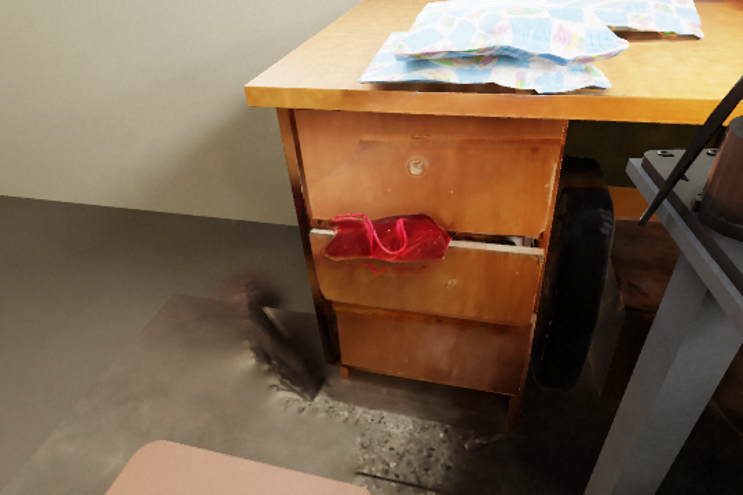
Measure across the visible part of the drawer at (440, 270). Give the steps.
Actual span ≈ 36.1 cm
Edges: (312, 253), (537, 284)
Span in pixels = sqrt((537 - 312)^2 + (284 - 253)^2) = 227 px
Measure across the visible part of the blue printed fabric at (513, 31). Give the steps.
Actual span ≈ 22.8 cm
Edges: (410, 29), (614, 34)
Span in pixels = sqrt((614 - 410)^2 + (34 - 29)^2) = 204 px
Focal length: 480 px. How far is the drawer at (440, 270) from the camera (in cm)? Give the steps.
Distance from the camera = focal length * actual span / span in pixels = 480 * 36.1 / 227 = 76.3 cm
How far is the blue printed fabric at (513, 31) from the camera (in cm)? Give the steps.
Distance from the camera = focal length * actual span / span in pixels = 480 * 22.8 / 204 = 53.6 cm
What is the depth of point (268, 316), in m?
1.329
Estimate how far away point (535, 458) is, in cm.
96.2
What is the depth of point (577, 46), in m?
0.514
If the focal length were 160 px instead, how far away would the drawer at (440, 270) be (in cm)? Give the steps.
Distance from the camera = focal length * actual span / span in pixels = 160 * 36.1 / 227 = 25.4 cm
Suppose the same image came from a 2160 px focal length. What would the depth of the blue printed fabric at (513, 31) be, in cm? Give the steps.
Distance from the camera = focal length * actual span / span in pixels = 2160 * 22.8 / 204 = 241.4 cm
